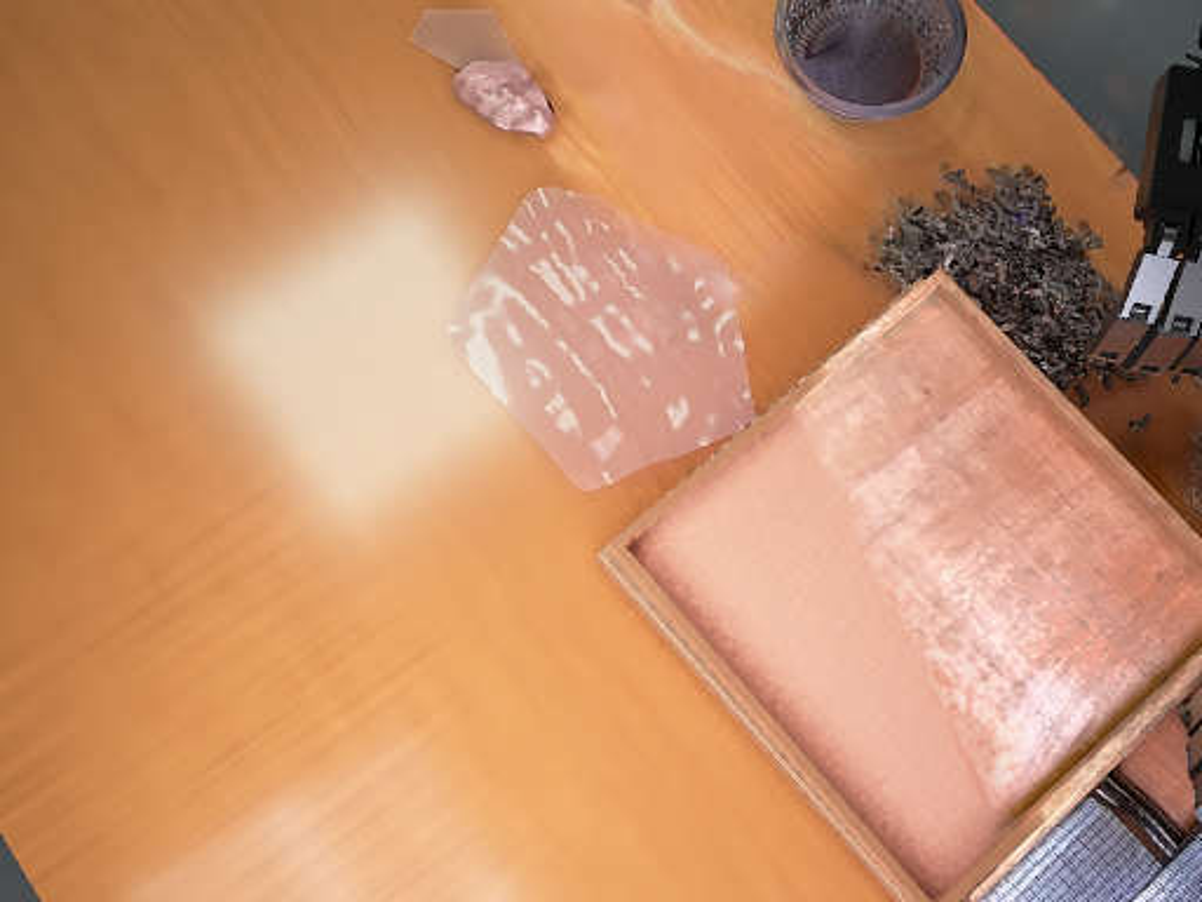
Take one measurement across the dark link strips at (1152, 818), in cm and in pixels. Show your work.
Actual span ≈ 8.1 cm
Edge pixels: (1105, 776), (1180, 843)
Span in pixels = √((1180 − 1105)² + (843 − 776)²) = 101 px
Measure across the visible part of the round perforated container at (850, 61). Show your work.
Actual span ≈ 17.0 cm
Edge pixels: (782, 61), (961, 61)
Span in pixels = 961 − 782 = 179 px
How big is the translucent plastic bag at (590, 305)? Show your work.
Actual span ≈ 28.8 cm
Edge pixels: (511, 216), (711, 441)
Span in pixels = √((711 − 511)² + (441 − 216)²) = 301 px
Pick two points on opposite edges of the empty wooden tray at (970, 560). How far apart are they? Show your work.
Actual span ≈ 40.5 cm
Edge pixels: (779, 400), (1097, 770)
Span in pixels = √((1097 − 779)² + (770 − 400)²) = 488 px
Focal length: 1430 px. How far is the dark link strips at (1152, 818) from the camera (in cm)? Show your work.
Depth = focal length × actual span ÷ span in pixels = 1430 × 8.1 ÷ 101 = 114.7 cm
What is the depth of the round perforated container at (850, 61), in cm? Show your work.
Depth = focal length × actual span ÷ span in pixels = 1430 × 17.0 ÷ 179 = 135.8 cm
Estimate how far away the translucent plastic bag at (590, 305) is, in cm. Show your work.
Depth = focal length × actual span ÷ span in pixels = 1430 × 28.8 ÷ 301 = 136.8 cm
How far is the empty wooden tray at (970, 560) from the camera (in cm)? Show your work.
Depth = focal length × actual span ÷ span in pixels = 1430 × 40.5 ÷ 488 = 118.7 cm
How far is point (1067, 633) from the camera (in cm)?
121.4
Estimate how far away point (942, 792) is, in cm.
117.8
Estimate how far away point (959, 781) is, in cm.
118.0
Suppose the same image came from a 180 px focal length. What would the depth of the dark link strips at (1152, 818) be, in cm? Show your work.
Depth = focal length × actual span ÷ span in pixels = 180 × 8.1 ÷ 101 = 14.4 cm
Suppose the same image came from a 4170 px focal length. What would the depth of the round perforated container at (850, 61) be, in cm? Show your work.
Depth = focal length × actual span ÷ span in pixels = 4170 × 17.0 ÷ 179 = 396.0 cm
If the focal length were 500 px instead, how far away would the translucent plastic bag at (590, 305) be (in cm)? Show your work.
Depth = focal length × actual span ÷ span in pixels = 500 × 28.8 ÷ 301 = 47.8 cm
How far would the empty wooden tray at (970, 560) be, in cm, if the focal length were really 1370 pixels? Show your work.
Depth = focal length × actual span ÷ span in pixels = 1370 × 40.5 ÷ 488 = 113.7 cm
